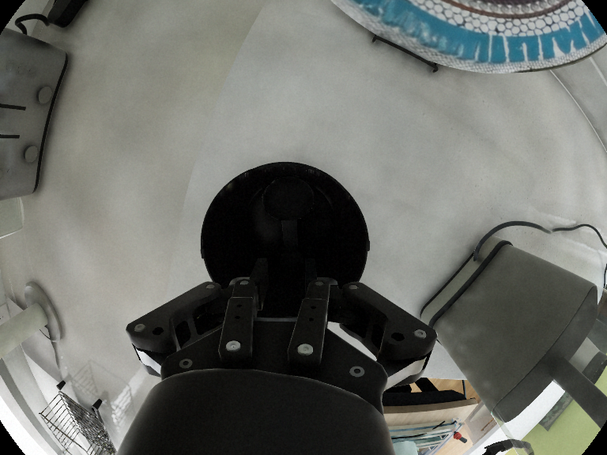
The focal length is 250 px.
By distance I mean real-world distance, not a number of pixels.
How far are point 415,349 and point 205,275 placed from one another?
0.286 meters

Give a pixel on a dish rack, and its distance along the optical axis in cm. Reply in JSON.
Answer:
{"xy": [98, 402], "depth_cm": 38.1}

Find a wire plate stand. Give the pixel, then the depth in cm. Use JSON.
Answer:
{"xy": [428, 62], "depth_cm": 23.4}

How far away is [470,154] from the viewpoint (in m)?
0.274

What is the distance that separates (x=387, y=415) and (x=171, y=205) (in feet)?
2.414

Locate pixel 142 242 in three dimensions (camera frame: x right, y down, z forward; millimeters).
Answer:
(-227, 21, 299)

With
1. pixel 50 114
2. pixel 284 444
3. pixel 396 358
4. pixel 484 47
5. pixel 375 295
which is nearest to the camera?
pixel 284 444

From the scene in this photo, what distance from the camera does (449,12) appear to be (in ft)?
0.567

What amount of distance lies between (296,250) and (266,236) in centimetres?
4.1

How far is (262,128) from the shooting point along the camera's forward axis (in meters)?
0.270

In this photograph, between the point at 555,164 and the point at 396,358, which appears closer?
the point at 396,358

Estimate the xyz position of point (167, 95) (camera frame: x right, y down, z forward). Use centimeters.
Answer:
(-17.8, -17.1, 25.7)

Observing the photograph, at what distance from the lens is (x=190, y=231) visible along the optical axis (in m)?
0.295

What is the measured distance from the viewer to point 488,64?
20.7 cm

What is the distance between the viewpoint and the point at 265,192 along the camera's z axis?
23.9cm

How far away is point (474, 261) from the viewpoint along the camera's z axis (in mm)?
284

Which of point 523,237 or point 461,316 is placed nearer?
point 461,316

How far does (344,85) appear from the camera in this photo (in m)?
0.258

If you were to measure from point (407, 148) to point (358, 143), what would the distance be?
0.206 feet
